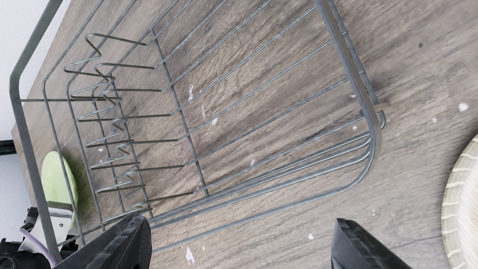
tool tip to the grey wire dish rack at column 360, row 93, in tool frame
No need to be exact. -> 0.05 meters to the right / 0.03 meters up / 0.05 meters forward
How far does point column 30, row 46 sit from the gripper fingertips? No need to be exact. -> Roughly 0.38 meters
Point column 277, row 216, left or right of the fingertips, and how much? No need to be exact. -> 0.03 meters to the right
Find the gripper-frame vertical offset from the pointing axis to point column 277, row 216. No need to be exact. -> 0.14 meters down
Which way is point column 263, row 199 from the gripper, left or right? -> Right
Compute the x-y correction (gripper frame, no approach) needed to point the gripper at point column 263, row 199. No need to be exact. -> 0.02 meters to the right / 0.13 meters down
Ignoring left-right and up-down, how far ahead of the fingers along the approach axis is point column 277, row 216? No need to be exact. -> Roughly 0.16 meters
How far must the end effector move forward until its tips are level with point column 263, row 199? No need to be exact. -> Roughly 0.17 meters
